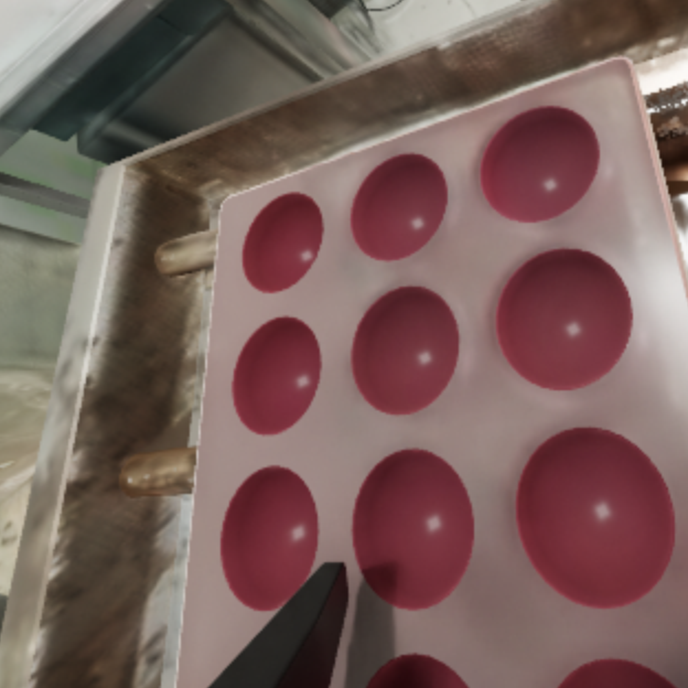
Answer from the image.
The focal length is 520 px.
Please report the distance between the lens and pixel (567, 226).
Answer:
Around 105mm.
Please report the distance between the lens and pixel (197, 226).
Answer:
Around 263mm.
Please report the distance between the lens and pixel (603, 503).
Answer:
Around 111mm.
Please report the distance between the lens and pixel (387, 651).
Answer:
Around 124mm.
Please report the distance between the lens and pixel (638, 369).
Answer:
Around 93mm.
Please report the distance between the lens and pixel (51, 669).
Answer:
Around 216mm.
